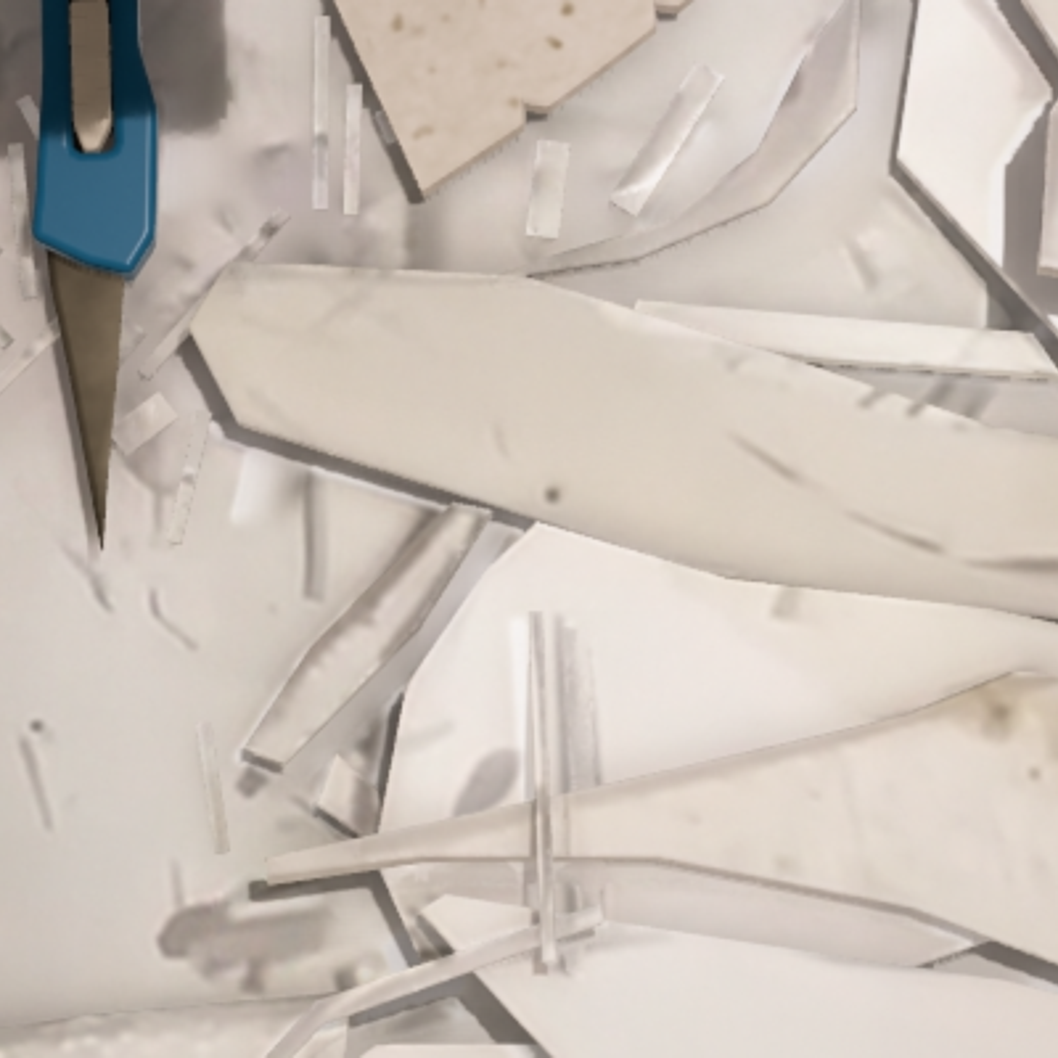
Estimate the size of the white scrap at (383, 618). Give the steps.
Real size ≈ 7.3 cm
Edge pixels: (252, 753), (490, 510)
Size in the image = sqrt((490 - 252)^2 + (753 - 510)^2) = 340 px
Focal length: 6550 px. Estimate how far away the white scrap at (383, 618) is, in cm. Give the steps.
Depth = focal length * real size / size in the image = 6550 * 7.3 / 340 = 140.6 cm
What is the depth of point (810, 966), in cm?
138.9
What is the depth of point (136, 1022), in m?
1.396
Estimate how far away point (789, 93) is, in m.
1.427
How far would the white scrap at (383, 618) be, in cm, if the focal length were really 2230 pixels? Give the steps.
Depth = focal length * real size / size in the image = 2230 * 7.3 / 340 = 47.9 cm
